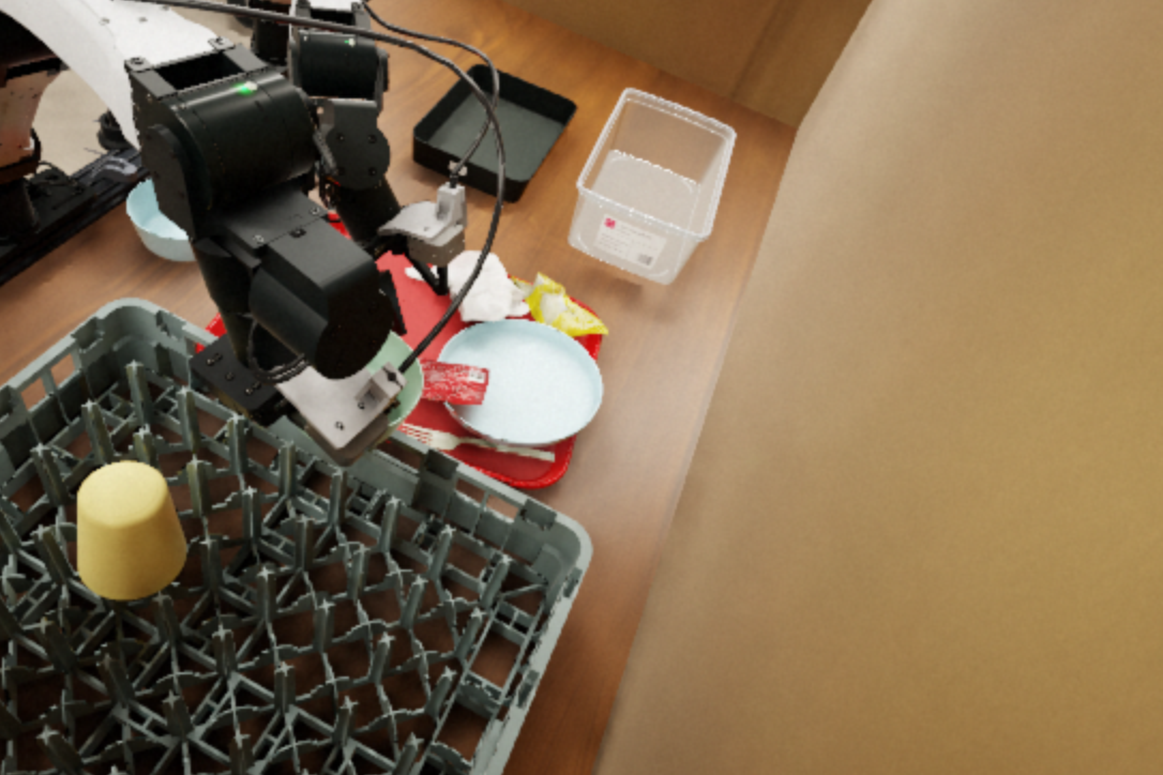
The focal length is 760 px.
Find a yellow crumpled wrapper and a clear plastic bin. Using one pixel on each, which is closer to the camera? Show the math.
Yellow crumpled wrapper: pixel (560, 317), depth ~ 91.9 cm
Clear plastic bin: pixel (637, 178), depth ~ 119.8 cm
Compare the depths: 91.9 < 119.8
Answer: yellow crumpled wrapper
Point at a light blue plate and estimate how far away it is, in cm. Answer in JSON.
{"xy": [521, 390], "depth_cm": 85.1}
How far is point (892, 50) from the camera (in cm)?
85.7
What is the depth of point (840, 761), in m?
0.27
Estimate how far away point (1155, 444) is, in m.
0.20
